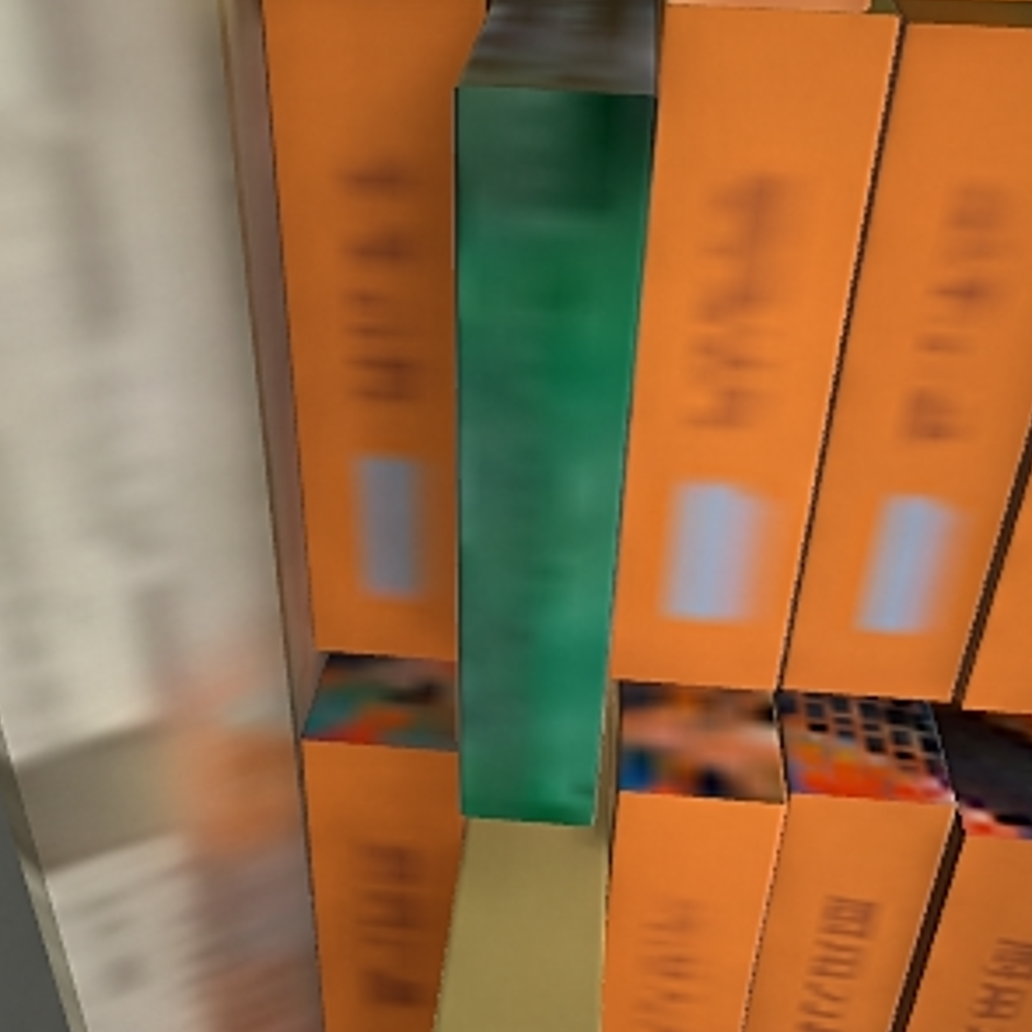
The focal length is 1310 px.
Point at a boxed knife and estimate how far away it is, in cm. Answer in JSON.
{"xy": [540, 585], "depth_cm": 17.4}
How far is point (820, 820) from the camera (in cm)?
22.6
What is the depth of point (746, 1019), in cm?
25.7
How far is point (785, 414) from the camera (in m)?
0.20
